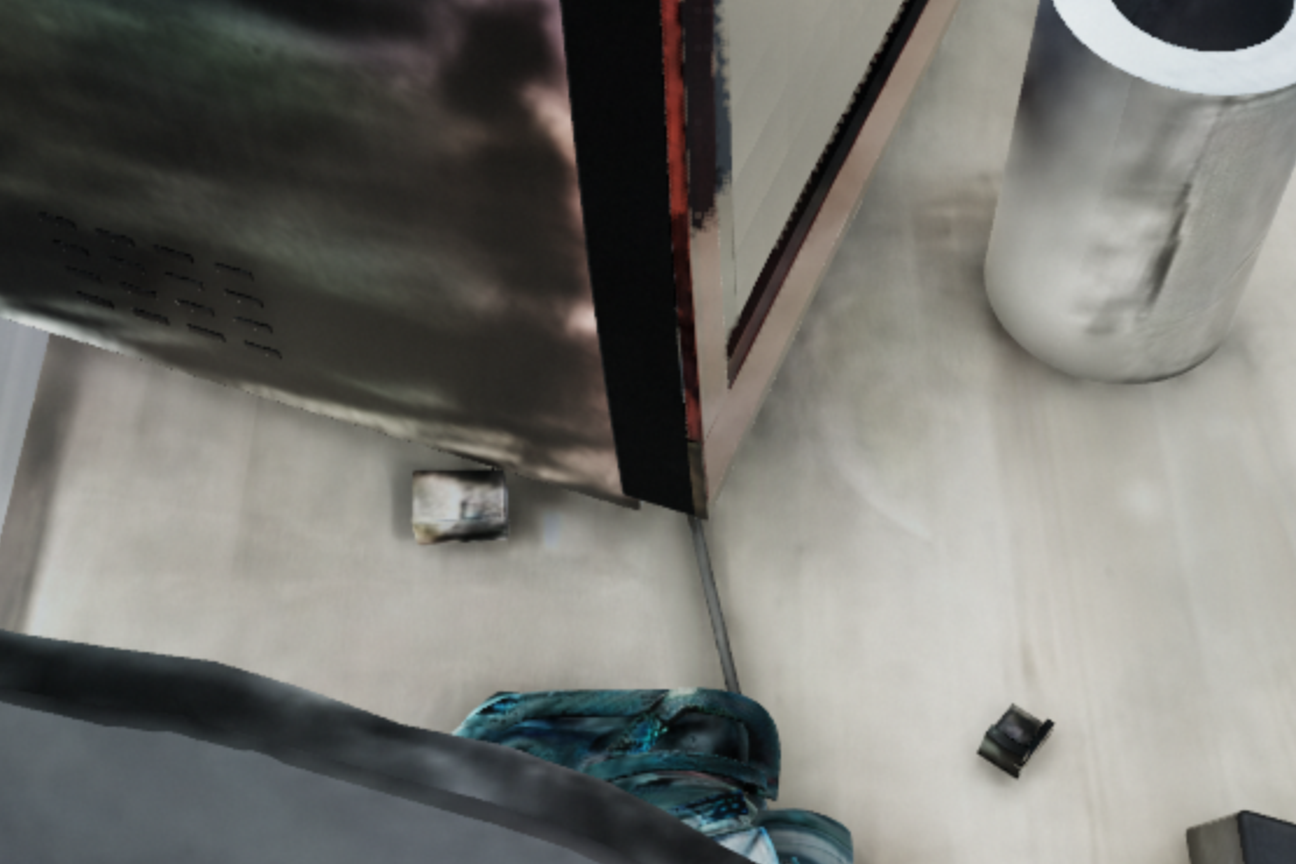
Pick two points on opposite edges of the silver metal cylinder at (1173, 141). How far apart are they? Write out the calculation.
Real size: about 9.7 cm
Edge pixels: (1023, 81), (1286, 186)
Apparent size = sqrt((1286 - 1023)^2 + (186 - 81)^2) = 283 px
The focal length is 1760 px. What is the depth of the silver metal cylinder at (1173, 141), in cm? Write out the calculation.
Distance from the camera = focal length * real size / apparent size = 1760 * 9.7 / 283 = 60.3 cm
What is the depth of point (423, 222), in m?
0.511
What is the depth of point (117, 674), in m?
0.258
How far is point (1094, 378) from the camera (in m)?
0.672
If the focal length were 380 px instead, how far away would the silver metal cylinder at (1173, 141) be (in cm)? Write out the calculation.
Distance from the camera = focal length * real size / apparent size = 380 * 9.7 / 283 = 13.0 cm
